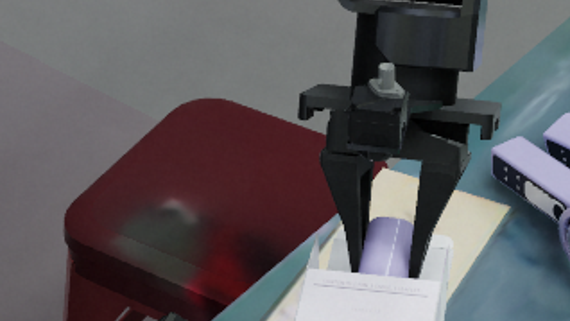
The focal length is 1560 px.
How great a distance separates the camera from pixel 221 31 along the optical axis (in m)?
2.710

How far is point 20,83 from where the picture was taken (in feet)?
8.583

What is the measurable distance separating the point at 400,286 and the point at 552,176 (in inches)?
15.69

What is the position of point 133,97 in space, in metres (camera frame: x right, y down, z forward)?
(-0.249, -0.103, 2.573)

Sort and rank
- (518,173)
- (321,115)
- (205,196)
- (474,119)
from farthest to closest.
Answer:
(321,115) → (205,196) → (518,173) → (474,119)

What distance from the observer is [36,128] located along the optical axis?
2.520 m

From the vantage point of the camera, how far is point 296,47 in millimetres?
2664

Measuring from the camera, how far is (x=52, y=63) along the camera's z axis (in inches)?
104.57

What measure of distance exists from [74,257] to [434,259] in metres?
0.836

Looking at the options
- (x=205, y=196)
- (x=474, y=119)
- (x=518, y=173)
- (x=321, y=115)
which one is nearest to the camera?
(x=474, y=119)

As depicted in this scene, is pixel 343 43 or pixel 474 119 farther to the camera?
pixel 343 43

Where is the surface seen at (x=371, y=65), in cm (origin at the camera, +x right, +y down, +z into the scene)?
(4.5, -4.9, 81.6)

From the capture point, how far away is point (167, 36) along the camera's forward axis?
270.4 centimetres

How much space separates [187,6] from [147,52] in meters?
0.151

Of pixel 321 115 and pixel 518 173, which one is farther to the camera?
pixel 321 115

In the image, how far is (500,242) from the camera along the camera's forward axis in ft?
3.845

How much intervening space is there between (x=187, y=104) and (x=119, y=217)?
20.3 centimetres

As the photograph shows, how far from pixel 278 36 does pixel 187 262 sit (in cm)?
114.1

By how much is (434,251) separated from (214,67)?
175.0cm

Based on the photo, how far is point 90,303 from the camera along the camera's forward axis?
169.5 centimetres

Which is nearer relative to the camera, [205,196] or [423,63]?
[423,63]

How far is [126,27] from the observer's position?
2730mm

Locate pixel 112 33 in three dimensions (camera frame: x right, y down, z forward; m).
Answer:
(-0.300, -0.221, 2.719)
